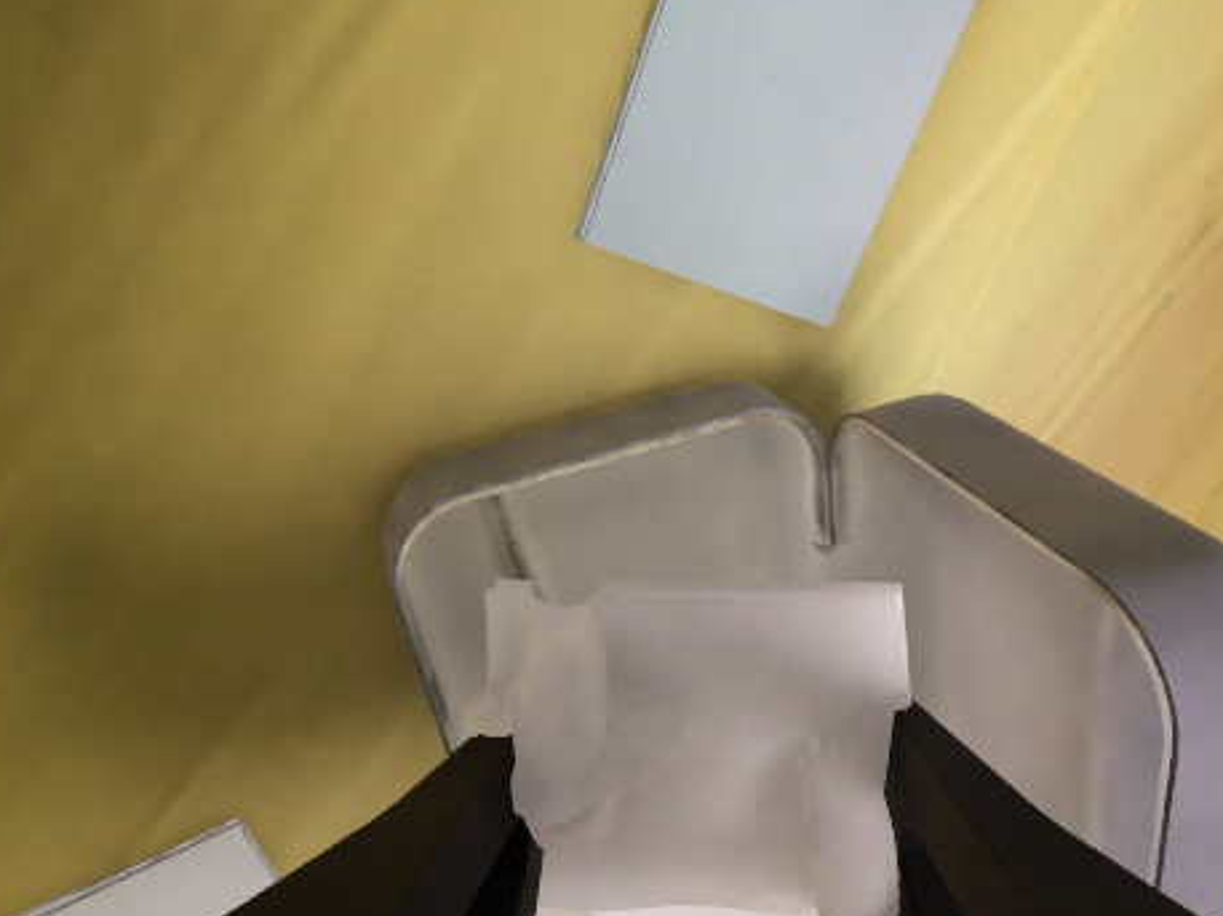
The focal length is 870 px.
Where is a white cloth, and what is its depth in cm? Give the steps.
Pixel: (741, 762)
Edge pixels: (513, 795), (883, 800)
Apparent span = √((883 - 513)² + (800 - 795)²) = 370 px
Physical span ≈ 4.1 cm
Depth = focal length · physical span / apparent span = 870 · 4.1 / 370 = 9.6 cm
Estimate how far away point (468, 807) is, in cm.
7.8
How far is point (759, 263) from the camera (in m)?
0.13
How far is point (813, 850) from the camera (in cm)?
10.0
